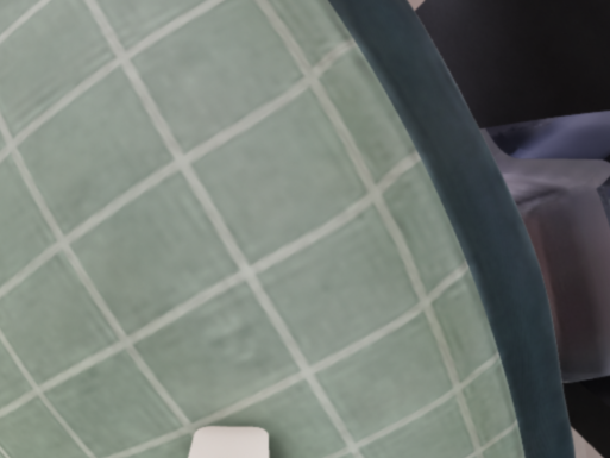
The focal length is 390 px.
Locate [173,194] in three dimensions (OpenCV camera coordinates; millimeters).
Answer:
(-39, -11, 109)

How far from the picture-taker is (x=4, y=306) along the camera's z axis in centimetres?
10.7

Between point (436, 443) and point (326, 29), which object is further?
point (436, 443)

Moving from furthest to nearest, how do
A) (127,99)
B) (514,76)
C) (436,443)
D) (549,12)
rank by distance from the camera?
1. (514,76)
2. (549,12)
3. (436,443)
4. (127,99)

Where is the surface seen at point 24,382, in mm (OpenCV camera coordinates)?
(-106, 56, 111)

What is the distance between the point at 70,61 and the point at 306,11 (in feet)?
0.245

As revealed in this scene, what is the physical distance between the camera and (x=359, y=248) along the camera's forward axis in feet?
0.384

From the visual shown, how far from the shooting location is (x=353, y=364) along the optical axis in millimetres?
122

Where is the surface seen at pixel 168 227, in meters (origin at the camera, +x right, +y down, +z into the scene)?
(-0.041, -0.001, 0.110)

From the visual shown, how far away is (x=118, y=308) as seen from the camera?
0.366 feet

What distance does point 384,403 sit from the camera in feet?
0.413

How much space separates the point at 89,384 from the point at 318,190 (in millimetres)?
103

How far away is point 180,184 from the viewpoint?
109mm

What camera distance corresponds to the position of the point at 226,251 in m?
0.113

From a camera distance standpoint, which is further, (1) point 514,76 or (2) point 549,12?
(1) point 514,76

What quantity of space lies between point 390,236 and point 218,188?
0.177ft

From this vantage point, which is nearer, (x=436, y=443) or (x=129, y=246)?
(x=129, y=246)

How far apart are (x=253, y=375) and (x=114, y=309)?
0.166 feet

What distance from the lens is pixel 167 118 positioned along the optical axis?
0.348ft

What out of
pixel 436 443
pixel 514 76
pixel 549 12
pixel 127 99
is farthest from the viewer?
pixel 514 76

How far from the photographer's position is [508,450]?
137 mm

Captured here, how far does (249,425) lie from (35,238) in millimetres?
98

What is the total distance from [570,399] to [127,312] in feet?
2.022
